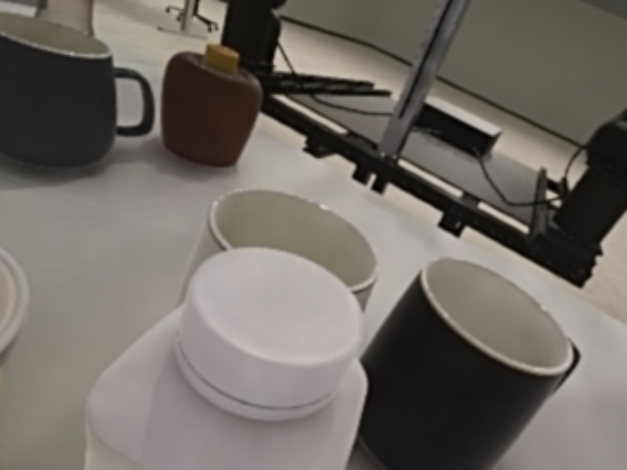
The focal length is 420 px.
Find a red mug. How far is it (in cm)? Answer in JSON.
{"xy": [201, 119], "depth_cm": 38.1}
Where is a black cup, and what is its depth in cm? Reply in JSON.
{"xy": [462, 325], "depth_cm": 26.1}
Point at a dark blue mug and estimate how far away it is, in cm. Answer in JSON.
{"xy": [57, 75], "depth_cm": 27.6}
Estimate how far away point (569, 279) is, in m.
0.644
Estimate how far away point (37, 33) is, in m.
0.319
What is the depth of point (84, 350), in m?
0.202
